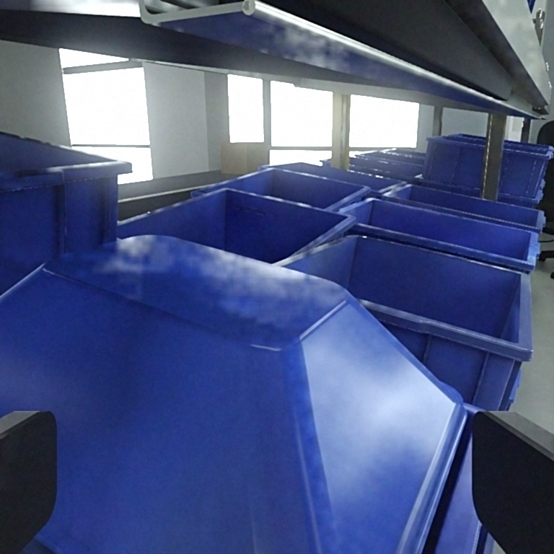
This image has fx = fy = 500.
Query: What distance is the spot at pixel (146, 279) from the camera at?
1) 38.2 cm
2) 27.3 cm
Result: 1)
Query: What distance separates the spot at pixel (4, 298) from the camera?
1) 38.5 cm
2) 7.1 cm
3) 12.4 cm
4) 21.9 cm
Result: 1)
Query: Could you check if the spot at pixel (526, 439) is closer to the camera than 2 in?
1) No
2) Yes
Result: 1)
